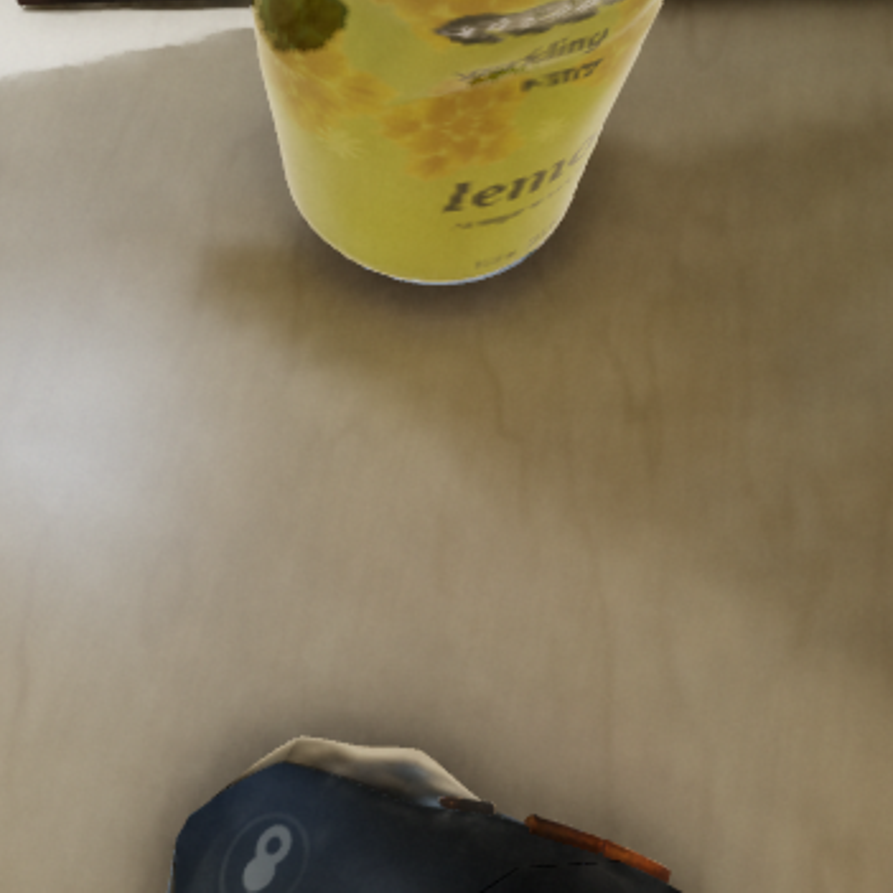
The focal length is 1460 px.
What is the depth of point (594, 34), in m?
0.261
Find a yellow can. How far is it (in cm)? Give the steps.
Location: (415, 41)
Opposite edges: (257, 39), (643, 39)
Apparent size = 643 - 257 = 386 px
True size: about 7.2 cm
Depth = focal length * true size / apparent size = 1460 * 7.2 / 386 = 27.2 cm
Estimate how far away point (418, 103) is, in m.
0.266
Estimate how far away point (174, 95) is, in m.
0.353
